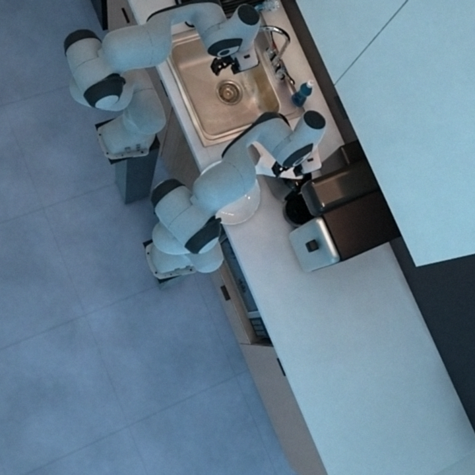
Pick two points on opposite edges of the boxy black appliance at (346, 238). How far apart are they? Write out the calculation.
Actual size ≈ 18.0 cm
Endpoints: (333, 208), (354, 256)
Apparent size = √((354 - 333)² + (256 - 208)²) = 52 px
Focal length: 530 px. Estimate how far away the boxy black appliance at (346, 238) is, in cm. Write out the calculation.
Distance from the camera = focal length × actual size / apparent size = 530 × 18.0 / 52 = 183.5 cm
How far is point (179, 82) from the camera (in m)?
2.13
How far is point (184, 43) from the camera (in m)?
2.17
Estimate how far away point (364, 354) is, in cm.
209.1
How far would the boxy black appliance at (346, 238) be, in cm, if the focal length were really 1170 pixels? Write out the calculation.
Distance from the camera = focal length × actual size / apparent size = 1170 × 18.0 / 52 = 405.0 cm
